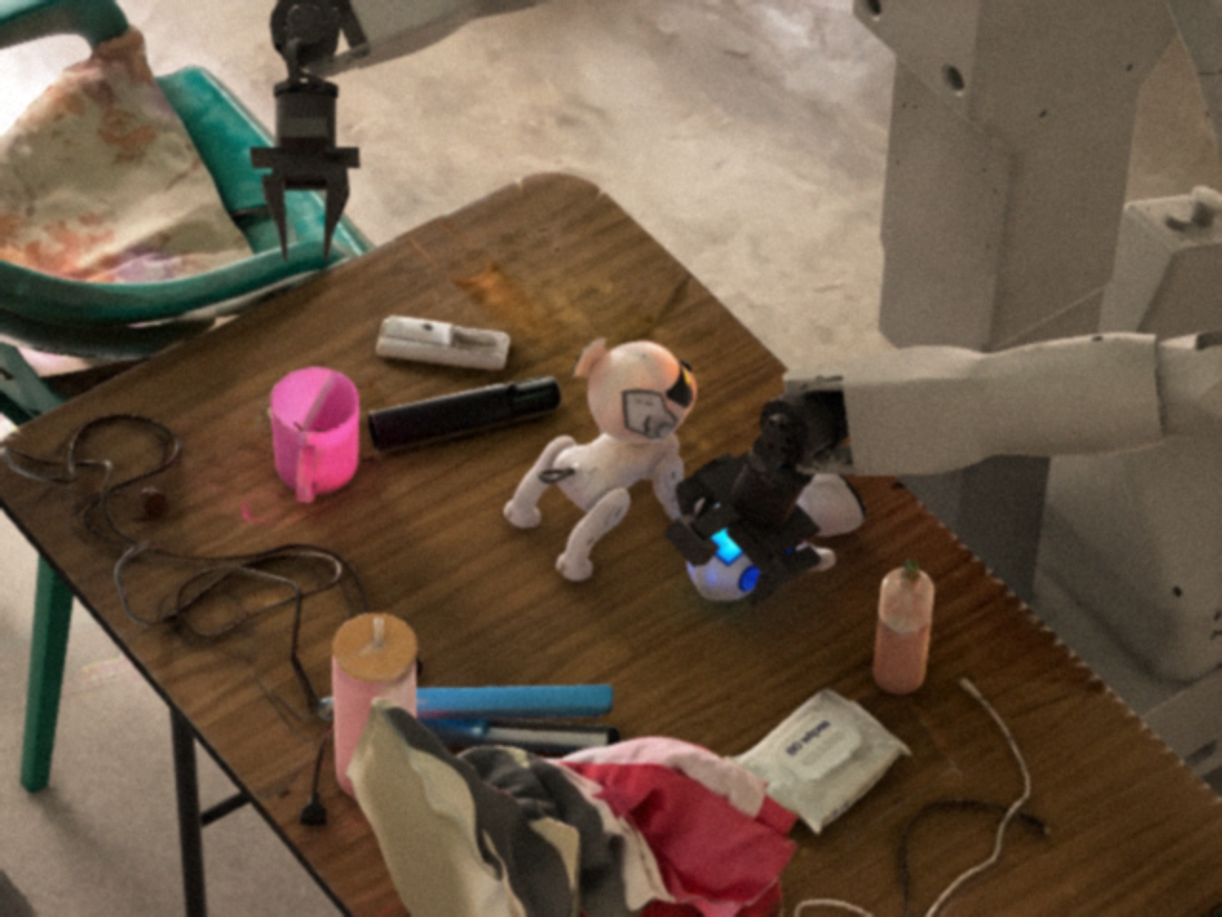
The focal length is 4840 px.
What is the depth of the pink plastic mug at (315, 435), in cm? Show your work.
Actual span ≈ 12.2 cm
Edges: (315, 366), (315, 496)
Span in the image = 496 - 366 = 130 px
Depth = focal length · actual span / span in the image = 4840 · 12.2 / 130 = 454.2 cm
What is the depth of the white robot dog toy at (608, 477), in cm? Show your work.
Actual span ≈ 23.3 cm
Edges: (562, 574), (669, 351)
Span in the image = √((669 - 562)² + (574 - 351)²) = 247 px
Depth = focal length · actual span / span in the image = 4840 · 23.3 / 247 = 456.6 cm
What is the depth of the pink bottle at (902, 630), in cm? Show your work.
Actual span ≈ 4.6 cm
Edges: (878, 628), (929, 633)
Span in the image = √((929 - 878)² + (633 - 628)²) = 51 px
Depth = focal length · actual span / span in the image = 4840 · 4.6 / 51 = 436.5 cm
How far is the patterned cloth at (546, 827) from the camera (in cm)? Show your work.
Actual span ≈ 37.5 cm
Edges: (359, 801), (790, 862)
Span in the image = √((790 - 359)² + (862 - 801)²) = 435 px
Depth = focal length · actual span / span in the image = 4840 · 37.5 / 435 = 417.2 cm
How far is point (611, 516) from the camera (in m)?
4.482
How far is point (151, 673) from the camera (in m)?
4.438
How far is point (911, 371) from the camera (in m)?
4.264
